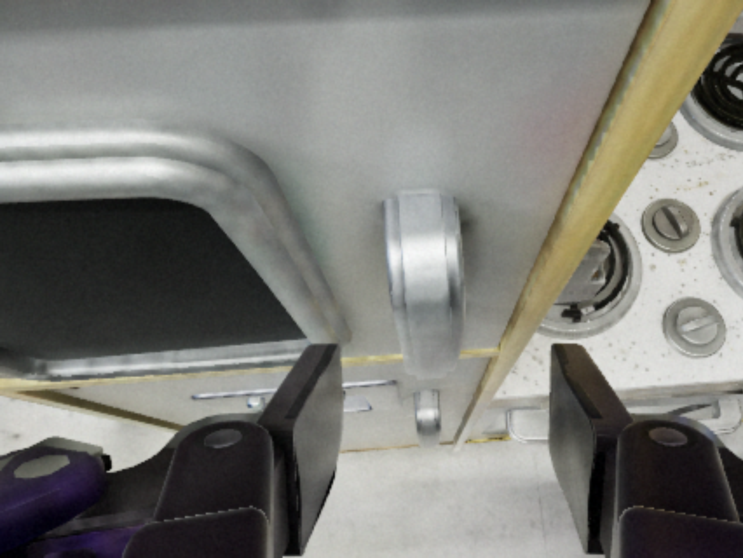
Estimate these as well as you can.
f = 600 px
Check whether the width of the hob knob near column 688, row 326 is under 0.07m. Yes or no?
yes

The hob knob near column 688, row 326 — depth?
0.489m

